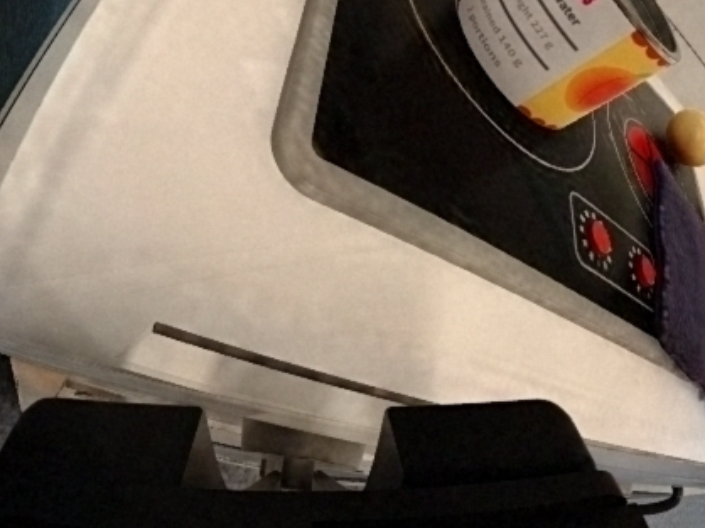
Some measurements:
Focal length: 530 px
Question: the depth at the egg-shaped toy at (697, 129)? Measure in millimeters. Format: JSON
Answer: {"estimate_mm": 239}

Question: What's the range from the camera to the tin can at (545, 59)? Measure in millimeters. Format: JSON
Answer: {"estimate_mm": 151}

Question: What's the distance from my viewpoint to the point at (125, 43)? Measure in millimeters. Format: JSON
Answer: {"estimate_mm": 99}

